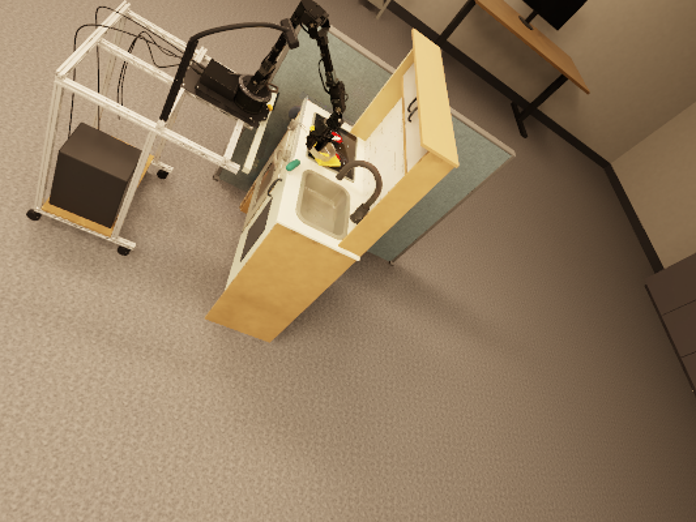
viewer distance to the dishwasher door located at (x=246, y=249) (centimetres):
156
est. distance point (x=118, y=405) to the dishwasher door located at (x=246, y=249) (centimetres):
62
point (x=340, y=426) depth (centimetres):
181
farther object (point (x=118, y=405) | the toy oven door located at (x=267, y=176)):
toy oven door located at (x=267, y=176)
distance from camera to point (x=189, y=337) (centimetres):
166
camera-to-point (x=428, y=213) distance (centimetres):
225
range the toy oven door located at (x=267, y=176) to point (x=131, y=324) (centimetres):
73
